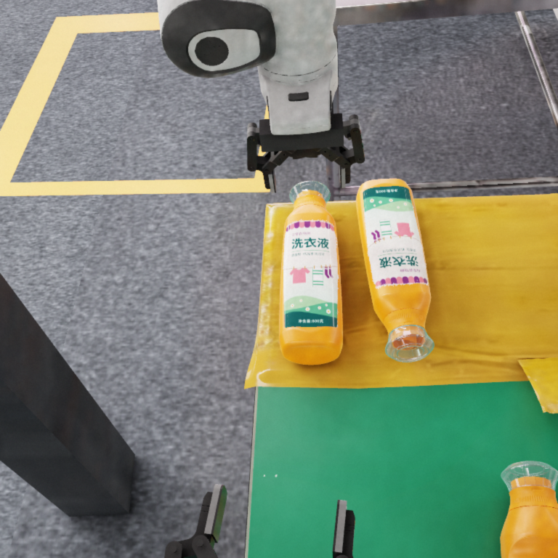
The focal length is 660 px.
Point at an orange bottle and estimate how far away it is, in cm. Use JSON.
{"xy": [309, 288], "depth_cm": 89.4}
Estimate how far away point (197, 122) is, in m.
2.276
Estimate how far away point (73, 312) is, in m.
1.857
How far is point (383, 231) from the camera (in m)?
0.939
